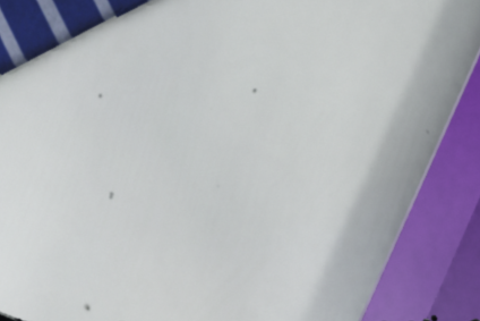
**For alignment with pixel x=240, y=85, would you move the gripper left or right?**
left

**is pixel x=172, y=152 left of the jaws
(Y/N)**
Y

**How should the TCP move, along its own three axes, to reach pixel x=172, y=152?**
left 2.0 inches, down 1.7 inches and forward 7.0 inches

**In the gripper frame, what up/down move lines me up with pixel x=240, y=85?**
down 0.5 inches

